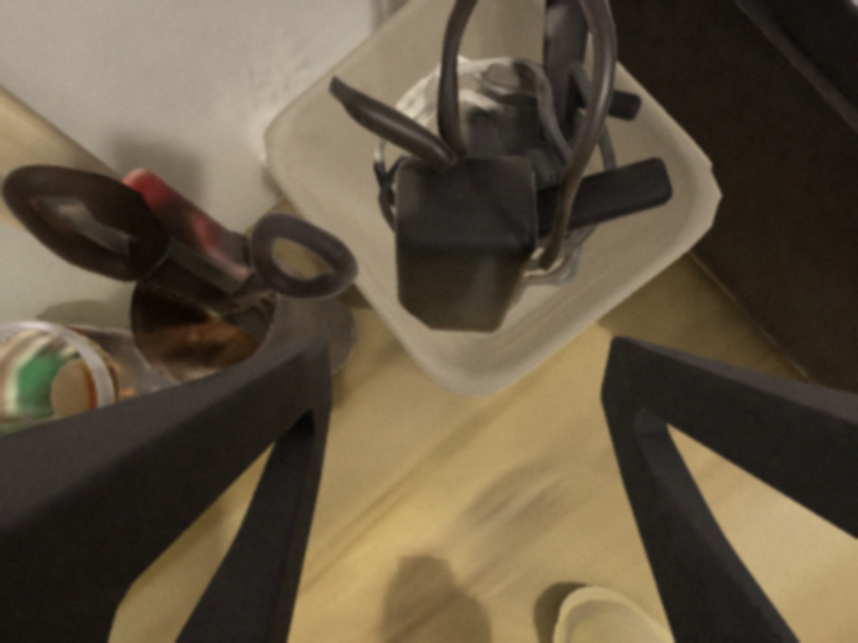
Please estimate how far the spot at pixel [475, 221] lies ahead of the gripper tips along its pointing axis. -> 5.8 cm
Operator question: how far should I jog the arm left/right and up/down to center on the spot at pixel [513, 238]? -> 1.6 cm to the right; 0.8 cm up
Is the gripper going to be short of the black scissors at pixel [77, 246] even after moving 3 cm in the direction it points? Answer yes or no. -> yes
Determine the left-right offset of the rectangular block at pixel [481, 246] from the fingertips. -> 0.8 cm to the right
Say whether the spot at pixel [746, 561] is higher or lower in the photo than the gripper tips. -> lower
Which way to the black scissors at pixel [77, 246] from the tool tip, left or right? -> left
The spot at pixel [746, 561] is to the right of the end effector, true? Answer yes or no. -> yes
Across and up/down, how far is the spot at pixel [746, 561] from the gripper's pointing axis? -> 15.4 cm to the right; 17.2 cm down
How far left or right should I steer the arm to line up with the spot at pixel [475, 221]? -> 0.6 cm to the right
